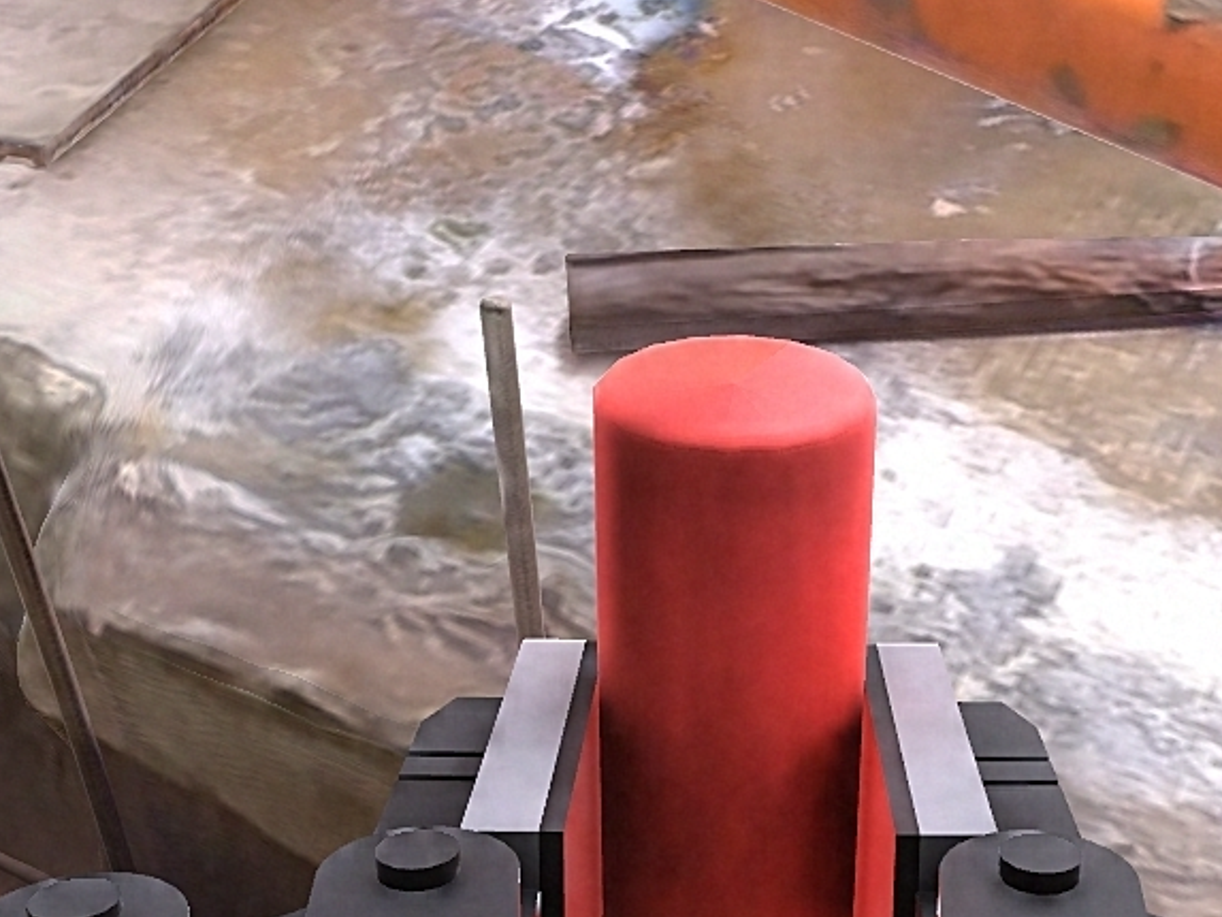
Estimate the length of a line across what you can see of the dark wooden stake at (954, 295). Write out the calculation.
Real size ≈ 5.0 cm
Opposite edges: (951, 241), (956, 330)
Size in the image = √((956 - 951)² + (330 - 241)²) = 89 px
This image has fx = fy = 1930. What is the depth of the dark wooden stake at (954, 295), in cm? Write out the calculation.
Distance = focal length × real size / size in the image = 1930 × 5.0 / 89 = 108.4 cm
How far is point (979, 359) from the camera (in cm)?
107.9
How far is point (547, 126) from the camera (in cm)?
124.0
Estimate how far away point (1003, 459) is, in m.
1.016
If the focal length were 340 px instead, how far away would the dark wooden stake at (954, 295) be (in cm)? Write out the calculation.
Distance = focal length × real size / size in the image = 340 × 5.0 / 89 = 19.1 cm
